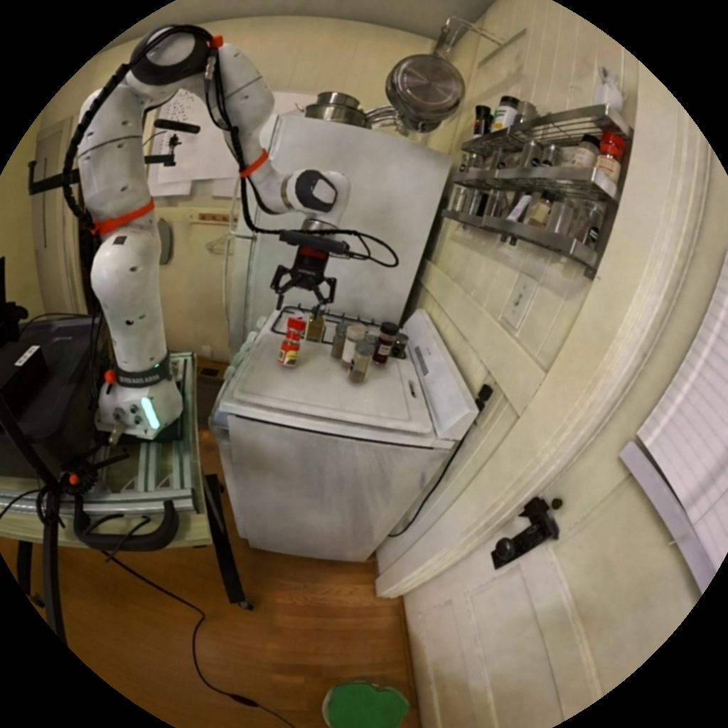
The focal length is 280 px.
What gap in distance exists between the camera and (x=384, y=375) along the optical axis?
0.743 metres

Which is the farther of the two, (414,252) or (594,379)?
(414,252)

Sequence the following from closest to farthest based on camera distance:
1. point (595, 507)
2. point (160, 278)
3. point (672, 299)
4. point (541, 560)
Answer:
point (672, 299), point (595, 507), point (541, 560), point (160, 278)

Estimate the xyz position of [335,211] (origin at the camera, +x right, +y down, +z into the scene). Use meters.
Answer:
(-0.063, -0.335, 0.557)

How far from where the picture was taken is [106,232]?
0.938 feet

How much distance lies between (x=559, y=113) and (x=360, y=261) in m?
0.850

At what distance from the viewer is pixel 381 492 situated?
0.754 meters

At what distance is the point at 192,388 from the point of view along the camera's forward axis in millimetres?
664

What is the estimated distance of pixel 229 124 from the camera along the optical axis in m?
0.298

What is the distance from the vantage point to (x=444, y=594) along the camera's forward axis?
0.714 m

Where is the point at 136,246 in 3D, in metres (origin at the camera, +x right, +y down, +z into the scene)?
(-0.301, -0.156, 0.266)

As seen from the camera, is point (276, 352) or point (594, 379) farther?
point (276, 352)

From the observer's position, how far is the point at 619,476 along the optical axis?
320 mm

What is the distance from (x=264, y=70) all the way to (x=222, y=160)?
685 mm

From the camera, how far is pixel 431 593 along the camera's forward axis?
0.788m

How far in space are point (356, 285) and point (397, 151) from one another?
554mm

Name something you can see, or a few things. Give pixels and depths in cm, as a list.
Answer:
- hanging metal pan [417,92]: 54.6 cm
- white board [333,394]: 62.2 cm
- spice jar [559,215]: 37.5 cm

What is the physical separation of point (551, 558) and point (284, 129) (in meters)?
1.462
